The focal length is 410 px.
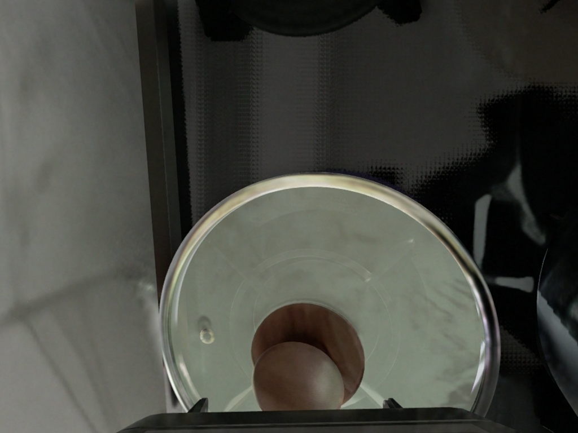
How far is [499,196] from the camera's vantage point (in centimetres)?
26.4

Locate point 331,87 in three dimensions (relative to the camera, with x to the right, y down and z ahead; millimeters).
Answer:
(28, -86, 276)

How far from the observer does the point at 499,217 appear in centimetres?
26.5

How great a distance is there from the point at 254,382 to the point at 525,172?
205 millimetres

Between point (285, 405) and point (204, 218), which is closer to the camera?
point (285, 405)

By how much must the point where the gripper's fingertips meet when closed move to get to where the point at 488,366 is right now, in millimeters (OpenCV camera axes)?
(106, 9, 61)

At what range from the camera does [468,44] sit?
0.840ft

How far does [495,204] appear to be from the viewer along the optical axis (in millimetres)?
265

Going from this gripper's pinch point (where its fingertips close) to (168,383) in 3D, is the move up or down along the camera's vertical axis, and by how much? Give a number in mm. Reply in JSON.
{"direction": "down", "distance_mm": 50}

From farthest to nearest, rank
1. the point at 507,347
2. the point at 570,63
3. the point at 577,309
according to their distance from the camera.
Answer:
the point at 507,347 > the point at 570,63 > the point at 577,309

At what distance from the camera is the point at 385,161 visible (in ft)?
0.90

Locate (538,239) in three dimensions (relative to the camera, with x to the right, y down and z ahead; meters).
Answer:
(0.158, 0.015, 0.262)

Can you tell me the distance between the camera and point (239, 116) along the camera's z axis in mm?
290

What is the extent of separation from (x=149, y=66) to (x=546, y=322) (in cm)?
27.9

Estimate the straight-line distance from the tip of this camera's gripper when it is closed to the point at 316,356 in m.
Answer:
0.03

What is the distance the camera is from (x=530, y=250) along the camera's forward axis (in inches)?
10.39

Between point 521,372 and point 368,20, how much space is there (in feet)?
0.82

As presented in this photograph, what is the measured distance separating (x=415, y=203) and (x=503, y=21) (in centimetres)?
12.9

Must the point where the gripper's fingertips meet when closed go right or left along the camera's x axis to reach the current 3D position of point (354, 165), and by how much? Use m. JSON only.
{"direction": "right", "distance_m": 0.041}

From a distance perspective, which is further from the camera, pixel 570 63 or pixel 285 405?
pixel 570 63

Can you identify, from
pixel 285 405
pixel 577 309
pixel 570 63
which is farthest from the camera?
pixel 570 63

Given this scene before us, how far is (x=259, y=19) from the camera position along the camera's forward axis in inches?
10.83

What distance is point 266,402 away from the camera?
20.3cm

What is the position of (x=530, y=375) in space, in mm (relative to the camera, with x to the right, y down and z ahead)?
(160, 105, 274)

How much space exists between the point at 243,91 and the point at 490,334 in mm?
215

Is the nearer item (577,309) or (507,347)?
(577,309)

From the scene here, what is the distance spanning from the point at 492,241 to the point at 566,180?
56mm
